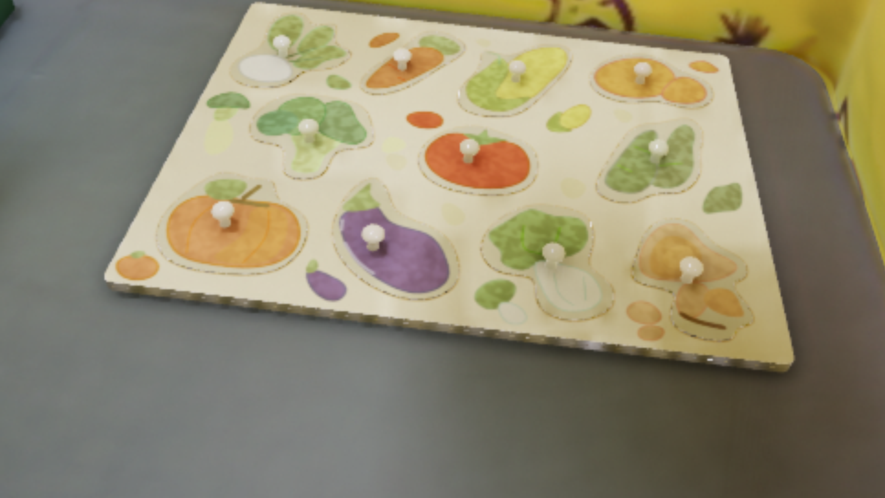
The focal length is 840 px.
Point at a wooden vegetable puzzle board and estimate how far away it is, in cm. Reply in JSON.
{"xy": [491, 306], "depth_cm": 36.2}
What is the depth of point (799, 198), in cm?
43.4
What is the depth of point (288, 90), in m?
0.46
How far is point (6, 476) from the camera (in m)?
0.30
